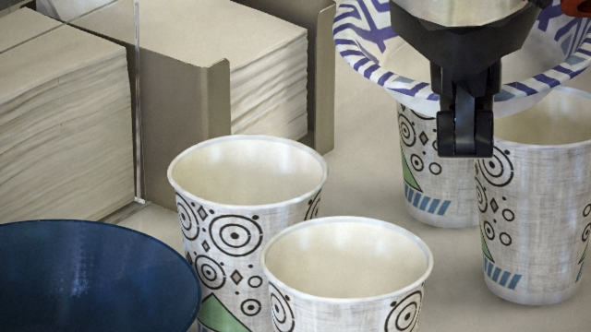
For this image, determine the depth of point (355, 316). (in mm) Leave out the unit.
1041
What's the range from the camera to point (341, 83)? (in mm) Leave out the unit.
1532
From where the camera stands, is point (470, 38) or point (401, 260) closer?
point (470, 38)
Does point (507, 213) or point (536, 11) sit farther from the camera?
point (507, 213)
is point (254, 314) further away than 3000 millimetres from cam
Yes or no?
No.
